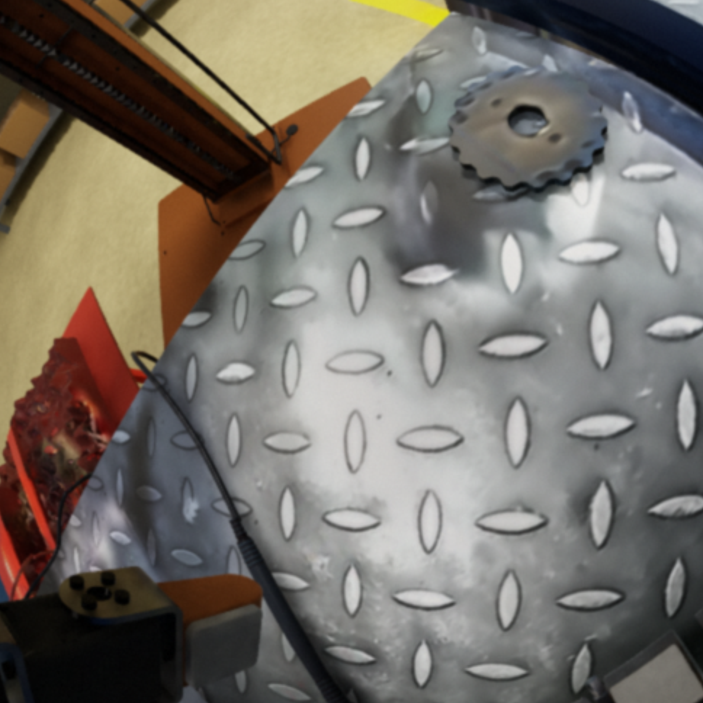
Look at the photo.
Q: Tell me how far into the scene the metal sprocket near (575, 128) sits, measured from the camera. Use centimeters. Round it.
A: 15 centimeters.
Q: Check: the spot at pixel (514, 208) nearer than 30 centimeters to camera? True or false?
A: True
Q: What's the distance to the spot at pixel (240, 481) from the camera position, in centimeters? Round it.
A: It's 20 centimeters away.
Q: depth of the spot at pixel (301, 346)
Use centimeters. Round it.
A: 20 centimeters or so.
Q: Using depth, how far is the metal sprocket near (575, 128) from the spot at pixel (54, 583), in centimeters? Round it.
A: Approximately 48 centimeters.
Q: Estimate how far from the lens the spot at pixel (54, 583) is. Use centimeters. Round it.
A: The spot at pixel (54, 583) sits about 28 centimeters away.
